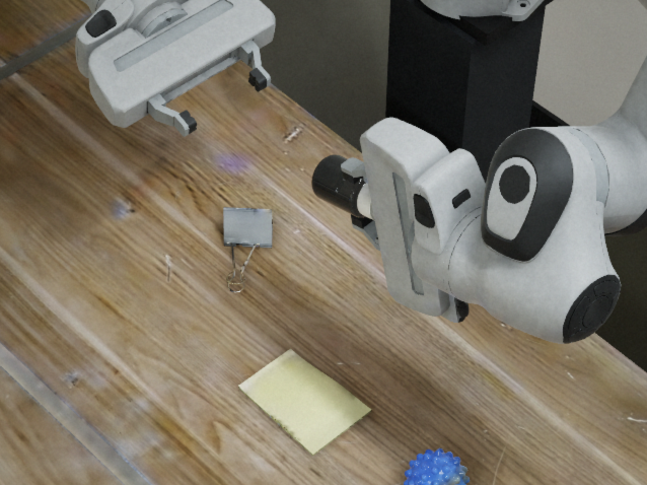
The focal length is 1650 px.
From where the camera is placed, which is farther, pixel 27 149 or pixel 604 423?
pixel 27 149

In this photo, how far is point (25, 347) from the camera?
171.5 centimetres

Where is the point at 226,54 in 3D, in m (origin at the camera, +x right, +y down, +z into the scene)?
(-0.098, -0.190, 1.661)

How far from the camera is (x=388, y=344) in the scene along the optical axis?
1718mm

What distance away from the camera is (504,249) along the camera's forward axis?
1.39 metres

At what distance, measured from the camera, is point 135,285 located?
5.806ft

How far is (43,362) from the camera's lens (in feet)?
5.58

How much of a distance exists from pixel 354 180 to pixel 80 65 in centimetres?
32.1

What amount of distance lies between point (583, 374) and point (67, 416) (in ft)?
1.73

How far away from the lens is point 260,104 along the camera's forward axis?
195.2 cm

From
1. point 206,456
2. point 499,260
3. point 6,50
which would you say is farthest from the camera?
point 6,50

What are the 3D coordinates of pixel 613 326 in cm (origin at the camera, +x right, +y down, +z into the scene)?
(49.8, 14.4, 283.8)

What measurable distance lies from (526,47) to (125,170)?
576 mm

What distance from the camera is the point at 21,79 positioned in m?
1.98

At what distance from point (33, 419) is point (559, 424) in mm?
527

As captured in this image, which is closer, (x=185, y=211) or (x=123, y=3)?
(x=123, y=3)

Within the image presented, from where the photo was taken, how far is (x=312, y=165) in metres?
1.89
